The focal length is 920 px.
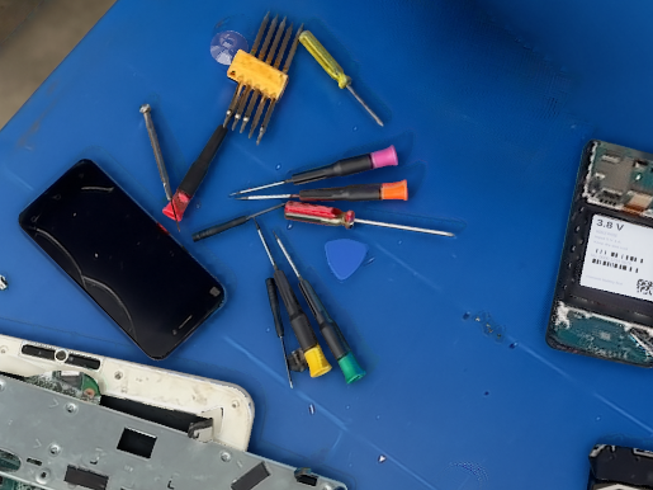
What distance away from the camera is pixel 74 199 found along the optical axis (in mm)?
662

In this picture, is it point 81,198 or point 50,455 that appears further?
point 81,198

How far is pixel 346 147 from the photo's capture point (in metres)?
0.683

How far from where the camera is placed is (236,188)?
26.56 inches

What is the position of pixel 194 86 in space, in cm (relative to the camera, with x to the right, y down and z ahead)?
(-10.0, -12.0, 70.0)

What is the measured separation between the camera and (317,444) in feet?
2.029

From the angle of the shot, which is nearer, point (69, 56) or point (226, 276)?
point (226, 276)

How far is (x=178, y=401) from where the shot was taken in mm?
616

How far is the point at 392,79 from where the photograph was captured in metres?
0.700

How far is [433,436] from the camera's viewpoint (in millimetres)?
619

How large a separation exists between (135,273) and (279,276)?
100mm

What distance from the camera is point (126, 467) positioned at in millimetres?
596

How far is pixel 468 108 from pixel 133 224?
26.2cm

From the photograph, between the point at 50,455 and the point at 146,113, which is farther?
the point at 146,113

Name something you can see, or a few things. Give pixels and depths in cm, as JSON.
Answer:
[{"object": "black phone", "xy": [96, 226], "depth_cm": 65.6}, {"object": "opened phone", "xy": [640, 240], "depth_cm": 65.4}, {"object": "yellow bit holder", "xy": [250, 78], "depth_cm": 68.6}, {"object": "grey metal bracket plate", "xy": [37, 420], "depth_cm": 60.3}]

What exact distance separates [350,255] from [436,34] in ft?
0.632

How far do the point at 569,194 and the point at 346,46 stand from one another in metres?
0.205

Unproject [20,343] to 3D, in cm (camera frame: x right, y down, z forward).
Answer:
(-20.6, 6.6, 63.0)
